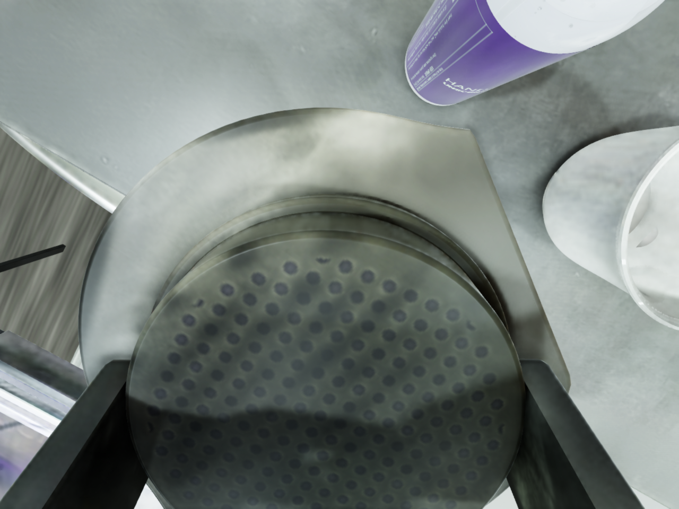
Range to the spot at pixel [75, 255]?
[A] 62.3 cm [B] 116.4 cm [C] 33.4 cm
[B] 116.4 cm
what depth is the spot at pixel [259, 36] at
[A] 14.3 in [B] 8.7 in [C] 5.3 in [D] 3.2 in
[B] 8.7 in
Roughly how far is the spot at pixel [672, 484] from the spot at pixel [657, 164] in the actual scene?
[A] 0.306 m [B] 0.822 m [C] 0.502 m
[A] 0.306 m
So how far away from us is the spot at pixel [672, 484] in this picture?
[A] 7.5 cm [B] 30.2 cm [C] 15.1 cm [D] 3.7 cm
[B] 30.2 cm
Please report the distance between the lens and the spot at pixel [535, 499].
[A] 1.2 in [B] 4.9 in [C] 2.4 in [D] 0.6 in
[C] 2.4 in
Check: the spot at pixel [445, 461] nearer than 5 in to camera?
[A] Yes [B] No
[A] Yes
